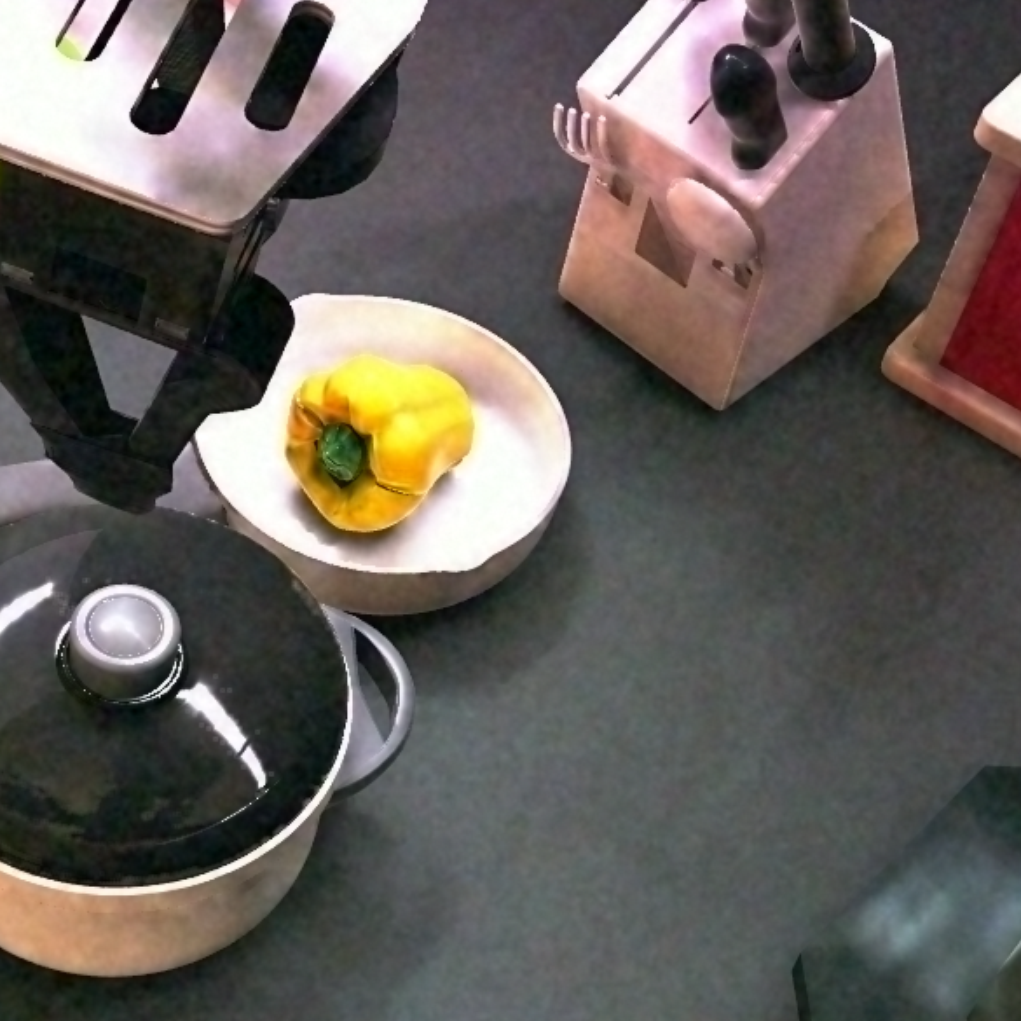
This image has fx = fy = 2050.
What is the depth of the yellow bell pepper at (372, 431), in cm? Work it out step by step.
Real span: about 5.5 cm
Opposite edges: (309, 495), (434, 370)
Span in pixels = sqrt((434 - 309)^2 + (495 - 370)^2) = 177 px
Depth = focal length * real span / span in pixels = 2050 * 5.5 / 177 = 63.7 cm
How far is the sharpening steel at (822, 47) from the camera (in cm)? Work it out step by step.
Real span: about 2.4 cm
Opposite edges: (791, 47), (874, 47)
Span in pixels = 874 - 791 = 83 px
Depth = focal length * real span / span in pixels = 2050 * 2.4 / 83 = 59.3 cm
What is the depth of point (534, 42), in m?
0.802
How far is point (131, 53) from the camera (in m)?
0.308
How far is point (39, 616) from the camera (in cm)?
50.7
